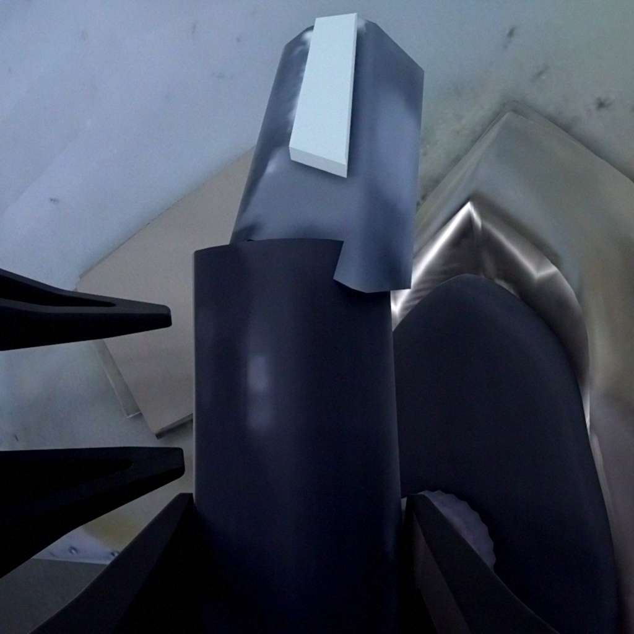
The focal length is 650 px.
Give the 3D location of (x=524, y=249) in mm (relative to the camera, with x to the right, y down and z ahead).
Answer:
(50, -16, 156)

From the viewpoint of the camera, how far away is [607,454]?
0.141 meters

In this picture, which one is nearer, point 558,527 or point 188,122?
point 558,527

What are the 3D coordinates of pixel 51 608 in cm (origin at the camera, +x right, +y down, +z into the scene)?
(-69.8, 76.8, 170.5)

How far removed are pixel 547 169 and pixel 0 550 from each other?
170 mm

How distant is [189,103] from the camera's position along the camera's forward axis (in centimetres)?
25.2

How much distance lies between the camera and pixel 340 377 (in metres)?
0.093

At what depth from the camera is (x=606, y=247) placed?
15.7cm

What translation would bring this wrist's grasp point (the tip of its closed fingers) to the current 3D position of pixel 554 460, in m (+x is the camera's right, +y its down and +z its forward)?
(0.053, -0.004, 0.029)

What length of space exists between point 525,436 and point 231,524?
76 millimetres

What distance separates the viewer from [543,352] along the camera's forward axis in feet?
0.465

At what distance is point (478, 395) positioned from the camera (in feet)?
0.488

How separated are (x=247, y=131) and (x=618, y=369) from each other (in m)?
0.157

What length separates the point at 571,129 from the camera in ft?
0.623

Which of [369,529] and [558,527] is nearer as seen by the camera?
[369,529]

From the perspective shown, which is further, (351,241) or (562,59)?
(562,59)

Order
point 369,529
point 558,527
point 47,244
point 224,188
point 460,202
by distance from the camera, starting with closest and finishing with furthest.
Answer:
point 369,529 < point 558,527 < point 460,202 < point 224,188 < point 47,244

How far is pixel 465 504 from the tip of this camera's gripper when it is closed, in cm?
5.4

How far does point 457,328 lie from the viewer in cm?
15.2

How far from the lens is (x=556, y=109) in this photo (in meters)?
0.190

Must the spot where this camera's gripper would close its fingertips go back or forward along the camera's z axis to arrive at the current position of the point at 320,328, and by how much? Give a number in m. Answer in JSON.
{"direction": "back", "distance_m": 0.018}

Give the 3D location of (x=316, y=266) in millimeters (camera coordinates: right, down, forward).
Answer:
(0, -7, 93)

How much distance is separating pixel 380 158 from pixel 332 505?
54mm

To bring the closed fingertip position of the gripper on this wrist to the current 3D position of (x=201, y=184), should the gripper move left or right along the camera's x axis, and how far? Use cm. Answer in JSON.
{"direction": "left", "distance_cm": 4.3}

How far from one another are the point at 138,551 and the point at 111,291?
0.217 metres

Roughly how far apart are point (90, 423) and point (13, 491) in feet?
0.406

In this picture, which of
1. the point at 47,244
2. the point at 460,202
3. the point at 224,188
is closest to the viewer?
the point at 460,202
